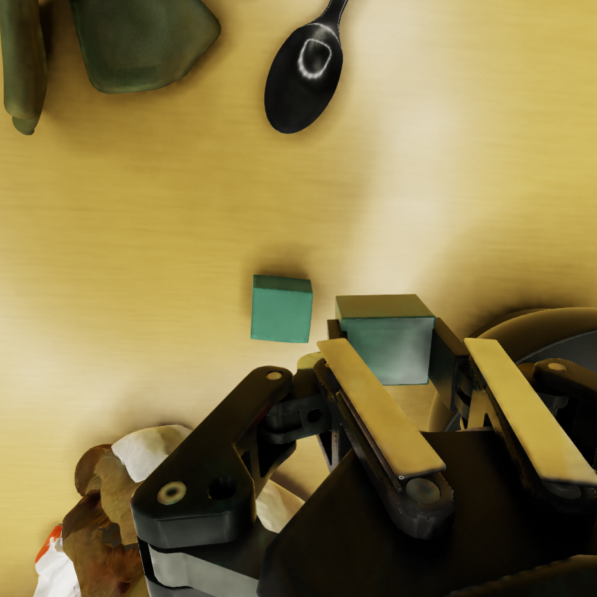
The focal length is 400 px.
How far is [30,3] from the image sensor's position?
5.53 inches

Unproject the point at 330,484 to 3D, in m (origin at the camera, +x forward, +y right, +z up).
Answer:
(0.082, 0.007, -0.039)

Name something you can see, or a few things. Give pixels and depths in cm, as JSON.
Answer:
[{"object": "black spoon", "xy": [311, 49], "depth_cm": 19.3}, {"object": "teal block", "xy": [273, 294], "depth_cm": 22.2}]

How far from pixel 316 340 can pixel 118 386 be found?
140 millimetres

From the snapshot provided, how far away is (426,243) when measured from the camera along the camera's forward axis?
238 millimetres

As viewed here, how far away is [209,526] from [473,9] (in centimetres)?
23.8

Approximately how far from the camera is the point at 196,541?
75mm

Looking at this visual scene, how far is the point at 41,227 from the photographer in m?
0.227

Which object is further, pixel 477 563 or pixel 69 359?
pixel 69 359

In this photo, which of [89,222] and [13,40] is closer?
[13,40]

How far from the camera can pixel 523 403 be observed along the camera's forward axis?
3.48 inches

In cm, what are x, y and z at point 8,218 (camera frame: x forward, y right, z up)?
(22.5, -16.1, 4.4)

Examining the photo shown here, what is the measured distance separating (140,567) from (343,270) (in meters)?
0.227

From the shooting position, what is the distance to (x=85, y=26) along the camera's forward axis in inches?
6.82

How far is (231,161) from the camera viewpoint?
0.215 m

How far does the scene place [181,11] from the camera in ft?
0.572

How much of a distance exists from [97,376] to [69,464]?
8.8 cm

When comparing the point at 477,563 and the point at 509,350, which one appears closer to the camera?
the point at 477,563
